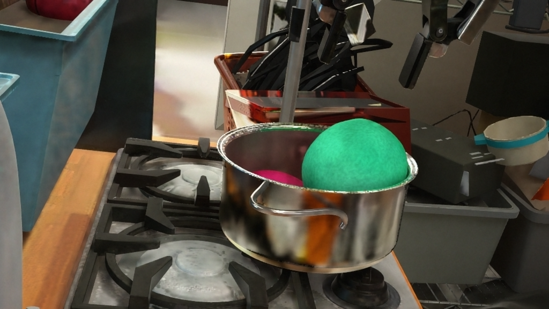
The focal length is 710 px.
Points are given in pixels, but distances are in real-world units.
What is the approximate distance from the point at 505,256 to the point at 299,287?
117.8cm

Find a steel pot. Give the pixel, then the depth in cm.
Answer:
(350, 227), 40.8 cm

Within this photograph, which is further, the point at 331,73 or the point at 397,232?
the point at 331,73

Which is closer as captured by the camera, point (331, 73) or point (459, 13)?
point (459, 13)

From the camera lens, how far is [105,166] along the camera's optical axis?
2.083 ft

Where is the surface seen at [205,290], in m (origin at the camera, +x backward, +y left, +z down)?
(-0.422, 0.041, 0.081)

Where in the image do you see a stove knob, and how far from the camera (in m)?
(370,291), 0.438 m

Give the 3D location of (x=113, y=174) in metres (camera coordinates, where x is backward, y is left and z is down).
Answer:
(-0.584, 0.132, 0.016)

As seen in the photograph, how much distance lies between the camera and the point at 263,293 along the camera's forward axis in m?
0.40

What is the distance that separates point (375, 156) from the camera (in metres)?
0.43

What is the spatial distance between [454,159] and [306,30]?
16.46 inches

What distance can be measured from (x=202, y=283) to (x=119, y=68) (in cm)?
28.0

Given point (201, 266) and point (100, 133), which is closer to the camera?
point (201, 266)

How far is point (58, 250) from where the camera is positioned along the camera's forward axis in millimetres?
483

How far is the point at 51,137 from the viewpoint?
0.39 metres

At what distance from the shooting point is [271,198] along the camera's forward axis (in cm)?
40.6

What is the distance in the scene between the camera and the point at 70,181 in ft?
1.95

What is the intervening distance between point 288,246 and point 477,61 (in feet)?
4.99

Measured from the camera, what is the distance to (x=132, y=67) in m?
0.64
